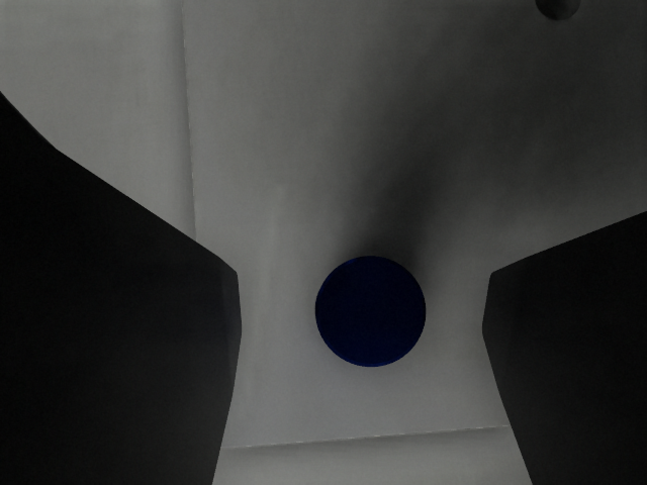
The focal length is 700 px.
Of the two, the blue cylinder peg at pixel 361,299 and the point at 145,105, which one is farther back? point at 145,105
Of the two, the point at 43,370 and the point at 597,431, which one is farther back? point at 597,431
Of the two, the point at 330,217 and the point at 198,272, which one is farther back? point at 330,217
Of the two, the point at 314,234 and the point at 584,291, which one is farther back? point at 314,234
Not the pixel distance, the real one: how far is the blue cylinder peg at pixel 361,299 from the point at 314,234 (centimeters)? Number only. 3.8
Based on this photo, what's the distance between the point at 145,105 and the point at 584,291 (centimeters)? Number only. 11.1
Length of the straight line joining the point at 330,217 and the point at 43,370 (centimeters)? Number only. 10.0
